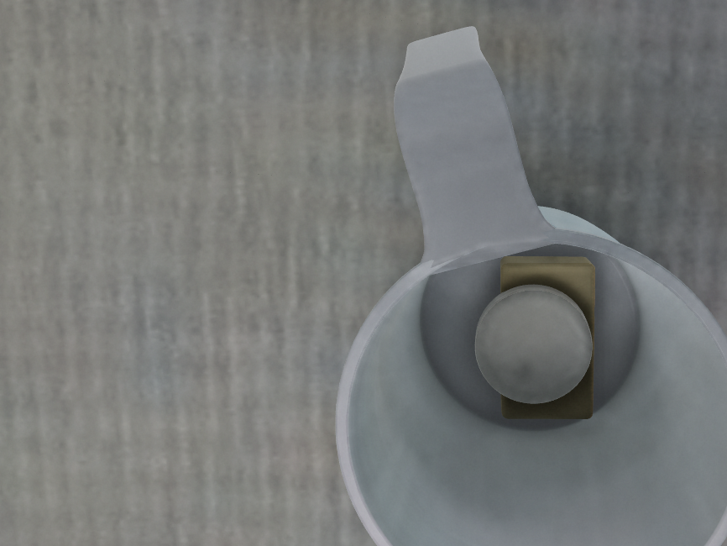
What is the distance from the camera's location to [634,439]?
0.957ft

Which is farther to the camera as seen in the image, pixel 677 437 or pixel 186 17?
pixel 186 17

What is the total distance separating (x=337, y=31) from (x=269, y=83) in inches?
0.92

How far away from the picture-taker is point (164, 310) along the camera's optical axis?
13.43 inches

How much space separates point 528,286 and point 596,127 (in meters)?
0.049

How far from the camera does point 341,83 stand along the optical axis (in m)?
0.325

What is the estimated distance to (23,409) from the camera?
351 millimetres

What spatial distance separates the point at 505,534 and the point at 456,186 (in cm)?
8.8

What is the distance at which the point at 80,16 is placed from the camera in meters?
0.330

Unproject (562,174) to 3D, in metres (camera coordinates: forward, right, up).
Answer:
(0.322, 0.054, 0.027)

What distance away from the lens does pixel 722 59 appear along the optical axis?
0.312 meters

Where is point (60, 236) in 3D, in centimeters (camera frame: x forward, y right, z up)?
(34.1, -8.5, 1.0)

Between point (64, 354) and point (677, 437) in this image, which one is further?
point (64, 354)

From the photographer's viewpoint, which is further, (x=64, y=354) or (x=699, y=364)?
(x=64, y=354)

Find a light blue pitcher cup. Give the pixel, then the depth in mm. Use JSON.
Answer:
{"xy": [637, 474], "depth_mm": 274}

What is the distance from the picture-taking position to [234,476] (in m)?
0.347

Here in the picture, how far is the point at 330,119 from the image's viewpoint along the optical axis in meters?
0.327

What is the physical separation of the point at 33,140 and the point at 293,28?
8.0 cm
